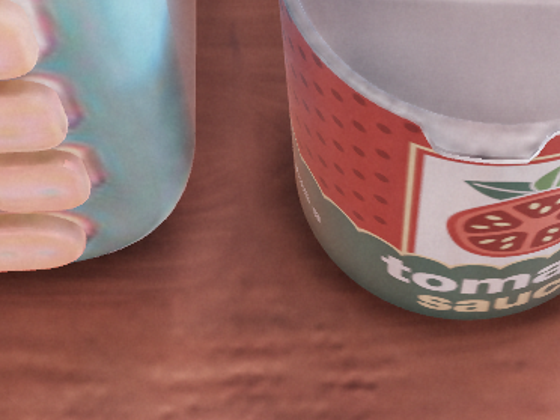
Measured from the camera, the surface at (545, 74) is 205 millimeters away.
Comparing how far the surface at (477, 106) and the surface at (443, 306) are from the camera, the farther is the surface at (443, 306).
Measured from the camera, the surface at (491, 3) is 210 millimeters away.
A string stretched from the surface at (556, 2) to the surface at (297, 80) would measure 41 millimeters.
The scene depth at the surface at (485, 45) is 208 millimeters.
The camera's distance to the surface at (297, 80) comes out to 223 millimeters.
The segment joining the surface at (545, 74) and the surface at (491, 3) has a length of 14 millimeters.
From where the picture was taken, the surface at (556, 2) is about 210 millimeters away.
